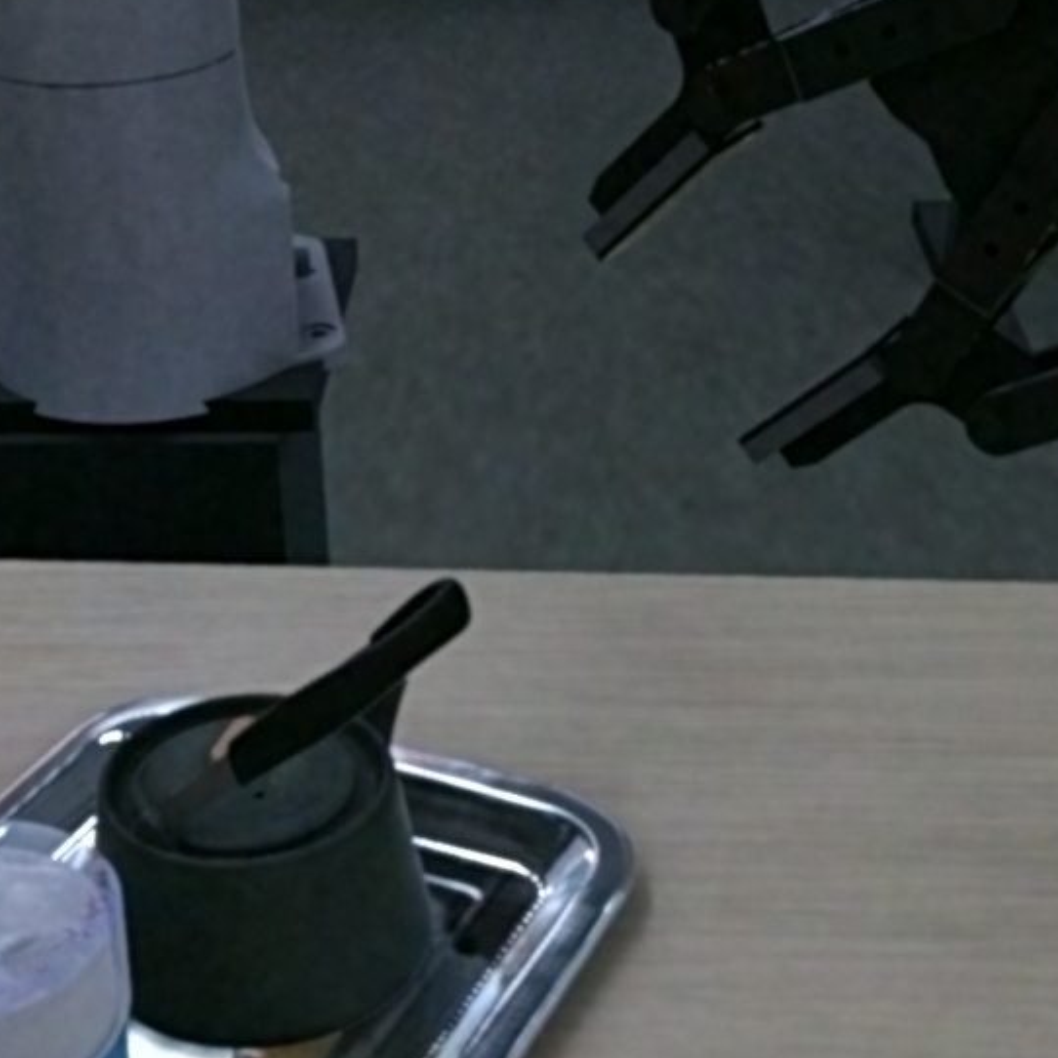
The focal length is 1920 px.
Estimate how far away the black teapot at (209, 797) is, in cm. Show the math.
True size ~ 8.4 cm
Edges: (97, 783), (409, 822)
Apparent size = sqrt((409 - 97)**2 + (822 - 783)**2) = 314 px
Depth = focal length * true size / apparent size = 1920 * 8.4 / 314 = 51.4 cm
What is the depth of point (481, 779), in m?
0.584
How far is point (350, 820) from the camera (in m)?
0.505
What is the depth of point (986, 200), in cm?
33.7
